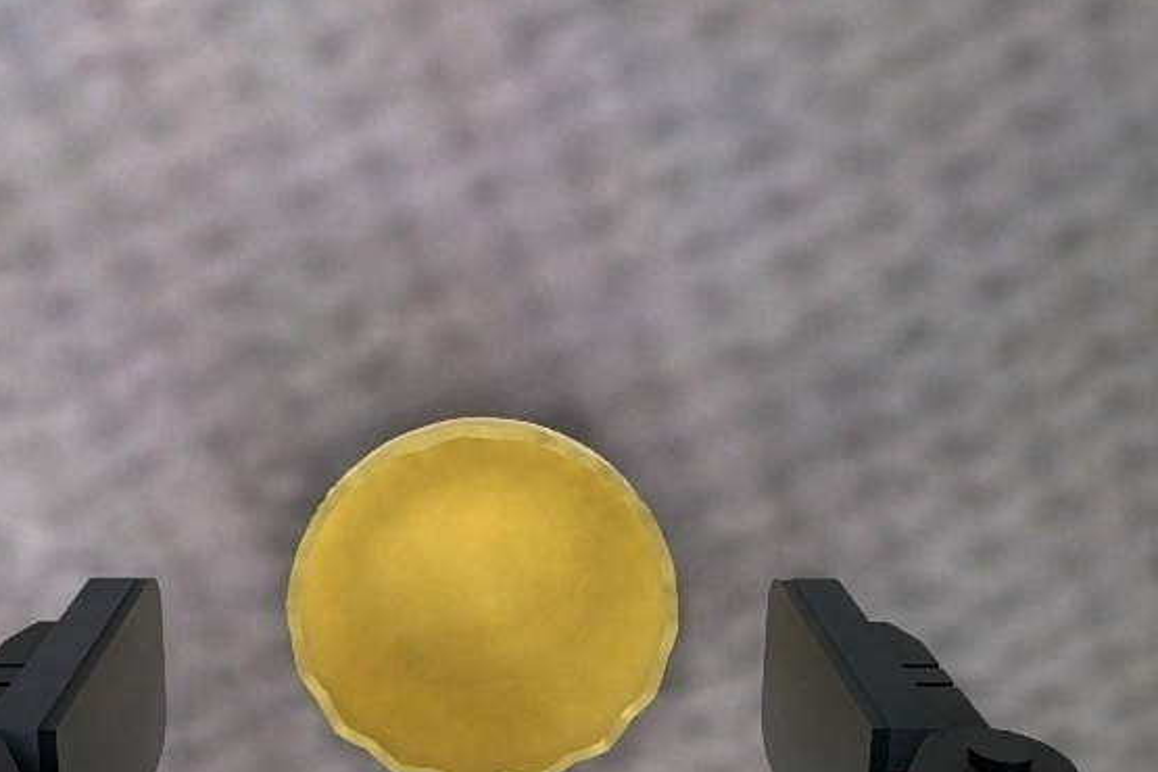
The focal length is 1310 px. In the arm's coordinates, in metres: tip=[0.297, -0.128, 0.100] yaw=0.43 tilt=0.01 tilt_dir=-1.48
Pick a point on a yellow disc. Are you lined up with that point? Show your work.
Yellow disc: pixel (480, 535)
Going straight down, the gripper lands at: (466, 571)
Offset right in the image ≈ 0.002 m
Offset up in the image ≈ 0.005 m
Image right, in the arm's axes = (cos(yaw), sin(yaw)) = (cos(0.43), sin(0.43)) = (0.909, 0.417)
Image up, in the arm's axes = (-sin(yaw), cos(yaw)) = (-0.417, 0.909)
Move = offset right × image right + offset up × image up = 0.002 × (0.909, 0.417) + 0.005 × (-0.417, 0.909) = (0.000, 0.005) m
Target = tip + move = (0.297, -0.128) + (0.000, 0.005) = (0.297, -0.123) m
Length of the move = √(0.000² + 0.005²) = 0.005 m
Lined up (within 0.02 m)? 0.005 < 0.02, so yes
